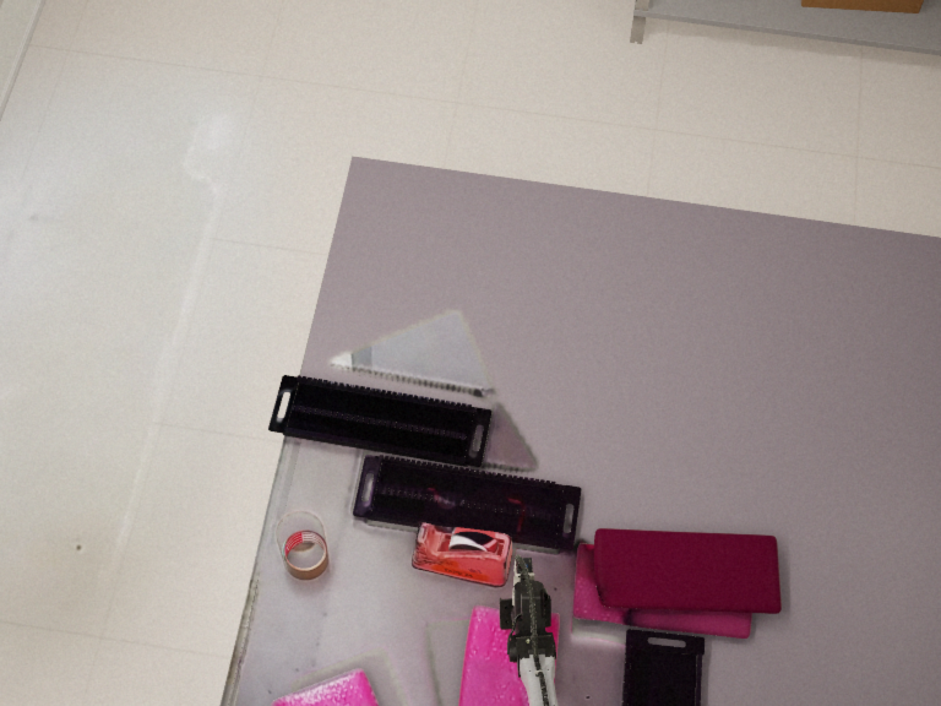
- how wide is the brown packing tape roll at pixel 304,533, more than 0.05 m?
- yes
